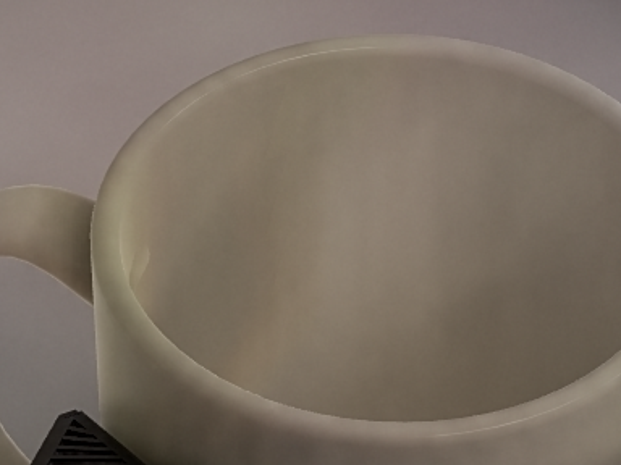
Comparing how far pixel (177,236) and pixel (8,294) are from the camera, the nearer is pixel (177,236).
Checking pixel (38,344) against pixel (545,96), the farther from the camera turns out to be pixel (38,344).
From the viewpoint of this photo, pixel (319,407) is 63.5 cm away.
Pixel (348,291) is at a depth of 62.0 cm.
The z-distance from the camera to pixel (327,125) is 59.8 cm.
